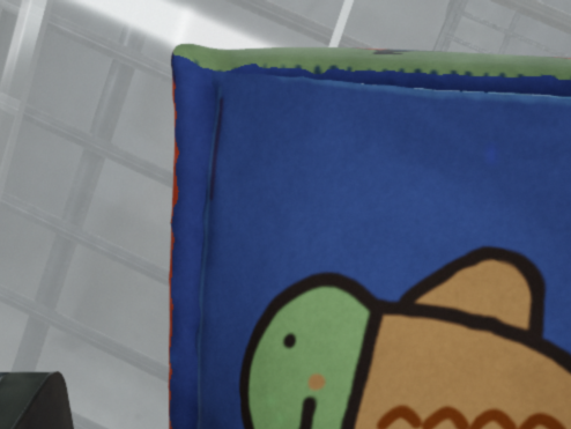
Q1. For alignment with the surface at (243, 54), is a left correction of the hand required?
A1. Yep

